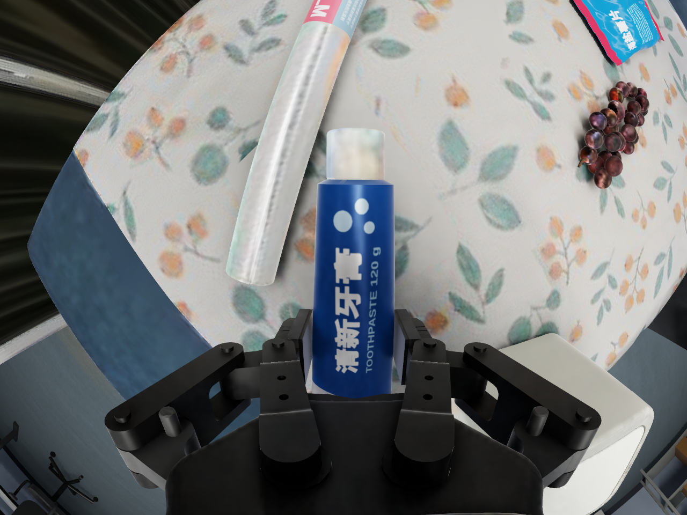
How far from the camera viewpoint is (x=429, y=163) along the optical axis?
0.741ft

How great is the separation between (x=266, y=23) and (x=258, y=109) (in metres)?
0.085

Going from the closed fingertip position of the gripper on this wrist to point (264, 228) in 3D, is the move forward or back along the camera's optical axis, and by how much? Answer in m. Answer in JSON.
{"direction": "forward", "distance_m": 0.054}

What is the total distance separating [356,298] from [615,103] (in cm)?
31.4

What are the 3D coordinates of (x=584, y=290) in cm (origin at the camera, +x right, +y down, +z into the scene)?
(25.3, 3.5, 24.5)

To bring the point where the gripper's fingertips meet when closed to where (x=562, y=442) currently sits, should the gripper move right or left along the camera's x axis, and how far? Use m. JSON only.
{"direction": "right", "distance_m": 0.053}

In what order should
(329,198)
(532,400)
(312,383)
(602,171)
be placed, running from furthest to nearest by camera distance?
(602,171)
(312,383)
(329,198)
(532,400)

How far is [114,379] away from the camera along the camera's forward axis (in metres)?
0.282

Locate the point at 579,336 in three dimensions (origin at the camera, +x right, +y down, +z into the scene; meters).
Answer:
(0.263, 0.088, 0.255)

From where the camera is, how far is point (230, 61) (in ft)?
0.688

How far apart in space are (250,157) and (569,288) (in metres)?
0.325

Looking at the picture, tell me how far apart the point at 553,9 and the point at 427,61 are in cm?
18.1

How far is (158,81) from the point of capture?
21.2cm

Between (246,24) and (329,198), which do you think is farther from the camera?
(246,24)

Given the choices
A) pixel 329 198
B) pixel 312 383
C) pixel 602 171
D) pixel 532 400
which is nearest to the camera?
pixel 532 400

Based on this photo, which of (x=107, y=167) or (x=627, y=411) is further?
(x=107, y=167)

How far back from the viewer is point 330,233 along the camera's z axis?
115 millimetres

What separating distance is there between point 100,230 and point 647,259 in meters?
0.629

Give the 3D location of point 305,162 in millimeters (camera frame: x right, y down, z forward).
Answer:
(-27, -67, 204)

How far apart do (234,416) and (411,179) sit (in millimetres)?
202

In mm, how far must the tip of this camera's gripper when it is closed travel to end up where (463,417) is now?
149

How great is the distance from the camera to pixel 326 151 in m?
0.226

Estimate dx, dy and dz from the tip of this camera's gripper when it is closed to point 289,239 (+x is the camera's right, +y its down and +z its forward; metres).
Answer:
(-0.049, -0.051, 0.094)

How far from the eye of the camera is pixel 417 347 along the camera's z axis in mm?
104

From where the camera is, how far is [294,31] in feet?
0.668

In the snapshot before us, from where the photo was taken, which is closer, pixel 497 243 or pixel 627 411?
pixel 627 411

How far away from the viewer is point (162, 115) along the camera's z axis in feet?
0.719
